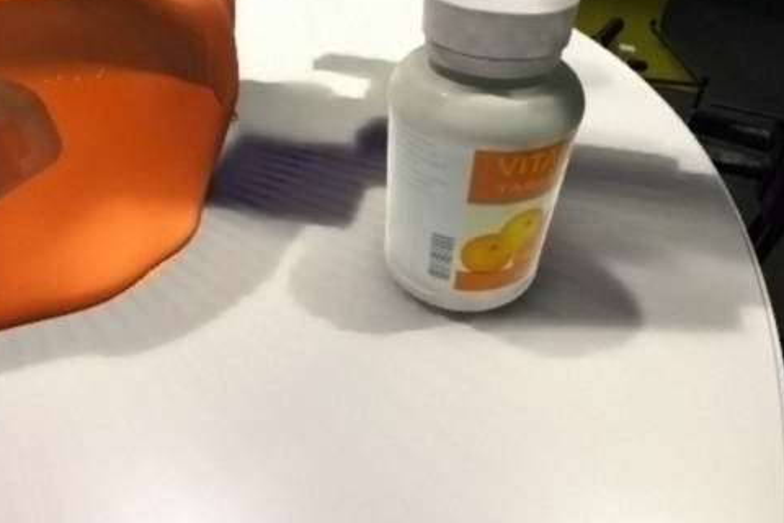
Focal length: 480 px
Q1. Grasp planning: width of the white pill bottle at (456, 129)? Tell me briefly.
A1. 2.0 inches, roughly.

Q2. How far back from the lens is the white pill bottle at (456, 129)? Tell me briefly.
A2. Around 4.7 inches.

